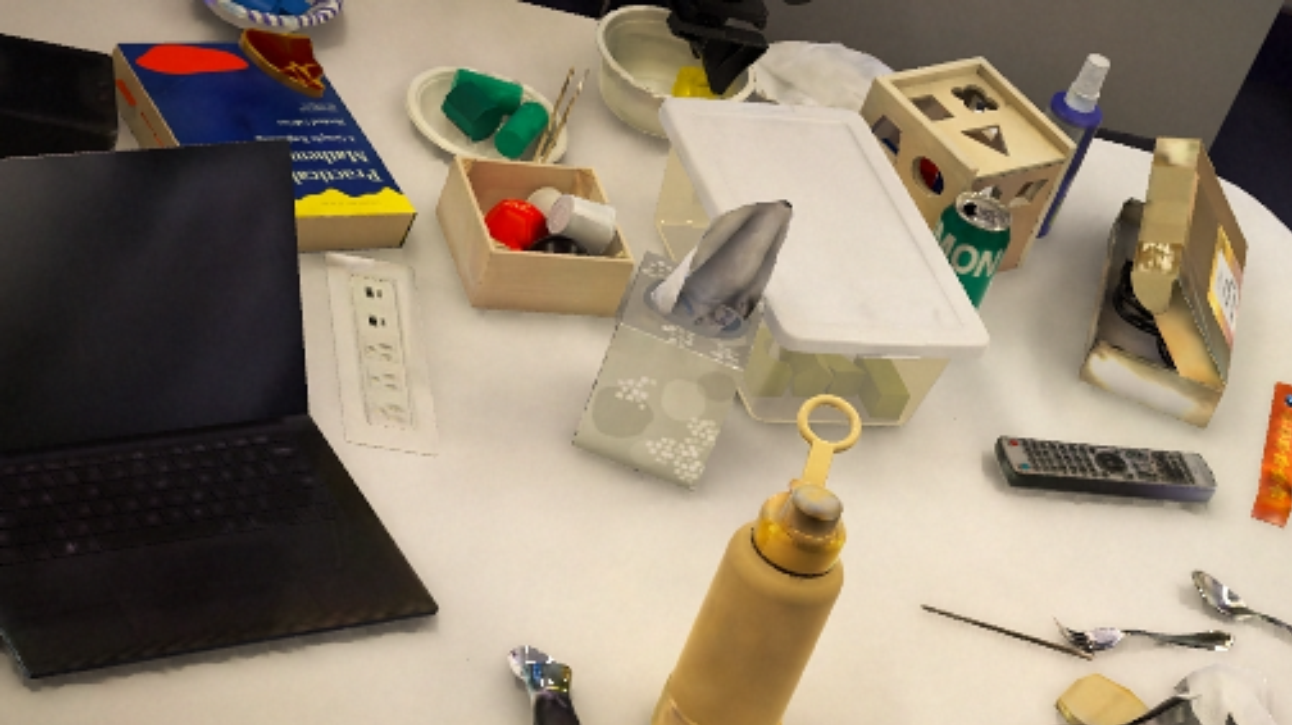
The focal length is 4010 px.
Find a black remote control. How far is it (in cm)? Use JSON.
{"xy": [1049, 462], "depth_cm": 344.6}
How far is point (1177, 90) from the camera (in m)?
5.249
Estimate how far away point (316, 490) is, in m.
3.099
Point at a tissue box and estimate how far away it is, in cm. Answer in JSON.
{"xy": [698, 367], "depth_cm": 321.2}
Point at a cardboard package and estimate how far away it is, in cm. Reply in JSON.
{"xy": [1195, 270], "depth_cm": 359.8}
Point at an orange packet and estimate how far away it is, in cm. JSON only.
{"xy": [1283, 426], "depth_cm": 364.8}
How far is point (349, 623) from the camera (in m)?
2.995
